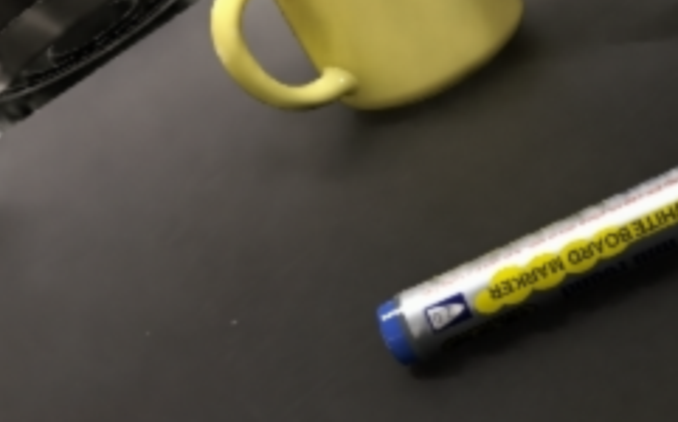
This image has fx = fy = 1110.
Q1. Which one's further back, the surface at column 122, row 136 or the black strap roll at column 35, row 43?
A1. the black strap roll at column 35, row 43

Q2. the depth at the surface at column 181, row 40 (mm)?
A2. 666 mm

Q3. Between the black strap roll at column 35, row 43 and the surface at column 113, row 161, how far is it (mm)?
A3. 214 mm

Q4. Is the surface at column 192, row 189 less than 600 mm away from where the picture was taken?
A4. yes

Q5. the depth at the surface at column 113, row 161 (mm)?
A5. 536 mm

